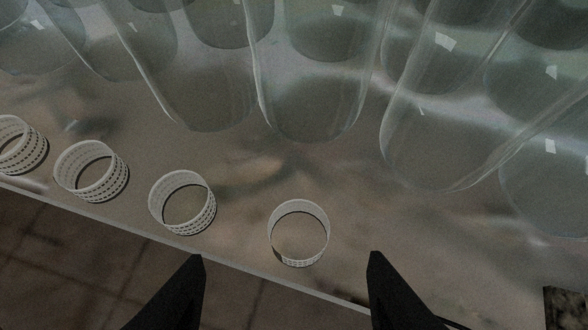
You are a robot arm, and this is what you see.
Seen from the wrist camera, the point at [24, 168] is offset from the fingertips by 16.5 cm left.
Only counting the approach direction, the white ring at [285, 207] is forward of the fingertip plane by 5.5 cm.
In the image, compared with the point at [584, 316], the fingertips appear higher.
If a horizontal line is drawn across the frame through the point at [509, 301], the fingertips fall above it.
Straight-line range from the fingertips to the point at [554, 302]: 14.4 cm.
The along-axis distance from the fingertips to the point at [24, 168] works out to 8.6 cm.
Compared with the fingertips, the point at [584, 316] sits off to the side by 14.5 cm right.
